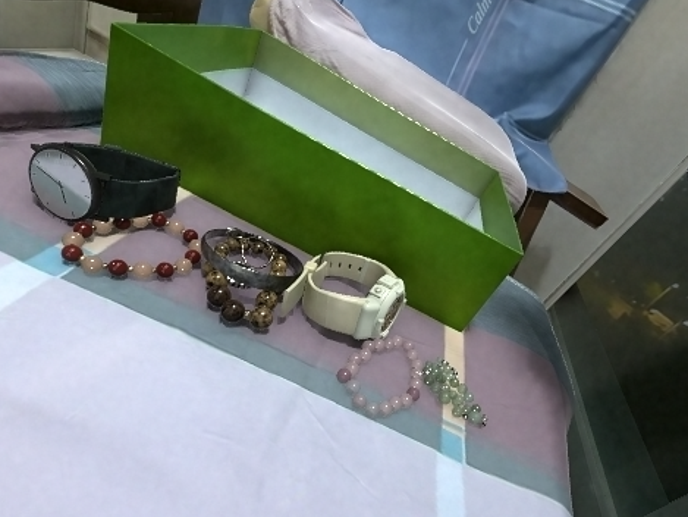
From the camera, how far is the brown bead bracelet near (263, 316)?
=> 0.213 metres.
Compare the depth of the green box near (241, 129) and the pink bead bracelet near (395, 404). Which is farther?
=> The green box.
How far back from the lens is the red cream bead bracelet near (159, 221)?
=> 0.247 metres.
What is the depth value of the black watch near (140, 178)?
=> 0.265 metres.
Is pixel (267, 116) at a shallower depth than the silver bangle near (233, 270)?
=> No.
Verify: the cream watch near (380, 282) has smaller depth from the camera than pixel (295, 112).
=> Yes.
